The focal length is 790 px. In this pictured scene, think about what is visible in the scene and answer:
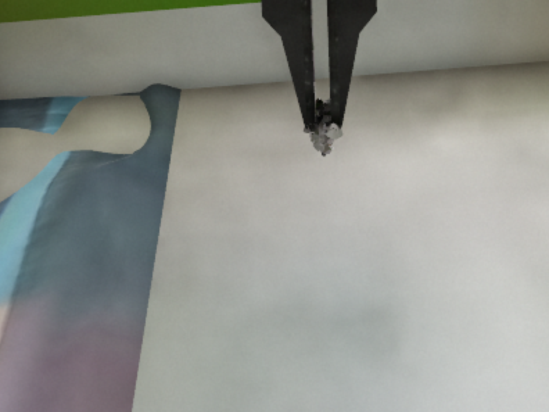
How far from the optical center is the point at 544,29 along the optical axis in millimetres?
308

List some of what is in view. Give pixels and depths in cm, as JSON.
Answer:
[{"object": "patterned bed sheet", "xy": [54, 282], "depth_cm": 25.4}]

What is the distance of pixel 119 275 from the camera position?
0.252 metres

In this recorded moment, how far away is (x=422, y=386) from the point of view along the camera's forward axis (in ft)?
0.731

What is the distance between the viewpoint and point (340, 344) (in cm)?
23.4

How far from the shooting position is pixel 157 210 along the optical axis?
0.275 meters

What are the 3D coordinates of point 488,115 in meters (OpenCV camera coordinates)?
(0.082, -0.035, 0.299)

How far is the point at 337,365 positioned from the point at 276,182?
0.255 ft

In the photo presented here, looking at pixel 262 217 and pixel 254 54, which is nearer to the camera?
pixel 262 217

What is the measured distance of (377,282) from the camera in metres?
0.249

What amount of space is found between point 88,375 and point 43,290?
1.57 inches

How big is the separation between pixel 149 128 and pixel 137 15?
0.141ft

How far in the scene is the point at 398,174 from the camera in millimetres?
281

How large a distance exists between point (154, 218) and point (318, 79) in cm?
9.5

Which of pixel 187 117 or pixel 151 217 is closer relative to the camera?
pixel 151 217

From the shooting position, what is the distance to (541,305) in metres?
0.238

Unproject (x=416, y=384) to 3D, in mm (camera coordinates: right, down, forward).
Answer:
(40, 50, 223)

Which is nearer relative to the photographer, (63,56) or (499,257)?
(499,257)
